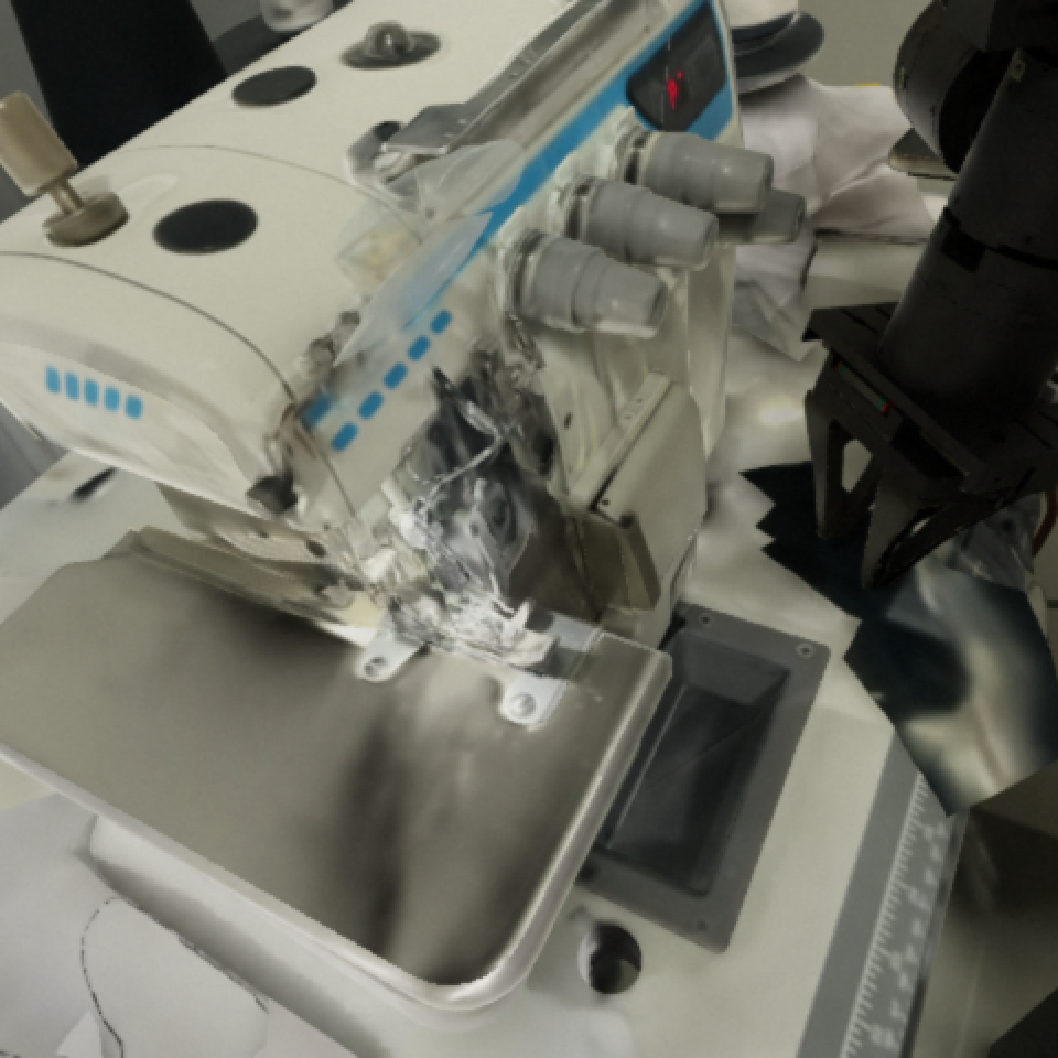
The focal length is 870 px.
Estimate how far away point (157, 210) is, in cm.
20.8
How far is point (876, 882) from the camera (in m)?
0.316
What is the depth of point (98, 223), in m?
0.199
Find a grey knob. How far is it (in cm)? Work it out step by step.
Pixel: (655, 241)
Opposite edges: (573, 200), (711, 255)
Apparent span = √((711 - 573)² + (255 - 200)²) = 149 px
True span ≈ 4.3 cm
Distance from the camera = focal length × true span / apparent span = 870 × 4.3 / 149 = 25.1 cm
